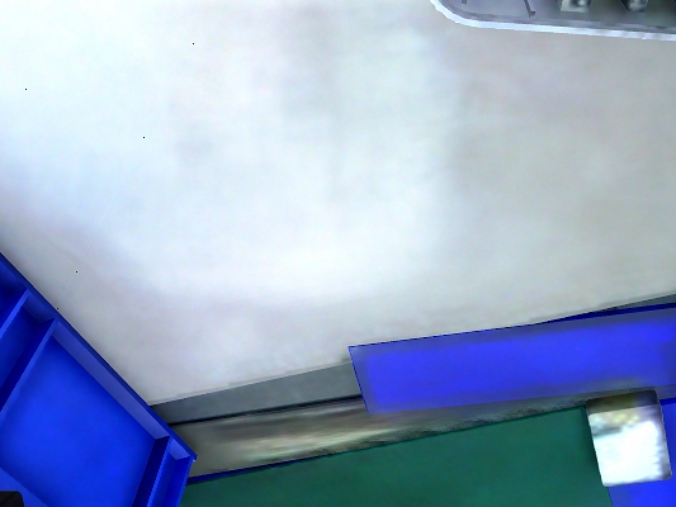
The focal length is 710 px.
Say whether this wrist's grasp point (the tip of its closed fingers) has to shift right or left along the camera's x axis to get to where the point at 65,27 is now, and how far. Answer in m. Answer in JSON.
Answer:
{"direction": "left", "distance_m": 0.082}

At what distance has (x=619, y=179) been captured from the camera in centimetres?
22.2

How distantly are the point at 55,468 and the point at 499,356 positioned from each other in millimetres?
171

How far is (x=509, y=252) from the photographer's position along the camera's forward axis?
0.24 meters

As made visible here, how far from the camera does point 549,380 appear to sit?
279 mm

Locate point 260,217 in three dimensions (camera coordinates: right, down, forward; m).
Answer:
(-0.026, -0.012, 0.243)

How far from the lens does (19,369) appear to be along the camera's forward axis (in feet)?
0.84

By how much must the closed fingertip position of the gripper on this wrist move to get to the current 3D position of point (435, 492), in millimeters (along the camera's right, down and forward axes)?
(42, 69, 219)

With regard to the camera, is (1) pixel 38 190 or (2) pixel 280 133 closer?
(2) pixel 280 133

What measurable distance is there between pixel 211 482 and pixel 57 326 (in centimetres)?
11.0

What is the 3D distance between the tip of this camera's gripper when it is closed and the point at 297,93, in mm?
139

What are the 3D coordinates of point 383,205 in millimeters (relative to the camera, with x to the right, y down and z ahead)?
(15, -16, 236)

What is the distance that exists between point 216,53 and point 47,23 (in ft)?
0.16

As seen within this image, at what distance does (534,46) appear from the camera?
19.8 centimetres

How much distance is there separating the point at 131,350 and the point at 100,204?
0.07 m

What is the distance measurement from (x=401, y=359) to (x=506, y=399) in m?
0.05

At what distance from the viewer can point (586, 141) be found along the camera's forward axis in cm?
21.5

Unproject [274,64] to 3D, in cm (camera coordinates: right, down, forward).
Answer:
(-1.8, -5.5, 20.9)

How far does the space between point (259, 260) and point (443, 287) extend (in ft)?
0.22

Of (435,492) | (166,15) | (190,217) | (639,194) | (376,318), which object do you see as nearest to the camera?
(166,15)

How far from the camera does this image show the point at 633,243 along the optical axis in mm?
236

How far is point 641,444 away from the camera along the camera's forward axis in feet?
0.93

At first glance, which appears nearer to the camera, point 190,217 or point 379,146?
point 379,146

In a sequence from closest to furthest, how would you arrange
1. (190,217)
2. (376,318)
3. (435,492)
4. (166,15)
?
(166,15), (190,217), (376,318), (435,492)

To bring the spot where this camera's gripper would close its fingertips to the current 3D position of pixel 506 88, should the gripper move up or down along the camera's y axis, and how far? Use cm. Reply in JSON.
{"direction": "up", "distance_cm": 8.9}

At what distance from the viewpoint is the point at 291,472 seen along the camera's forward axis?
327 mm

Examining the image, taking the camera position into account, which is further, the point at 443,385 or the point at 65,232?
the point at 443,385
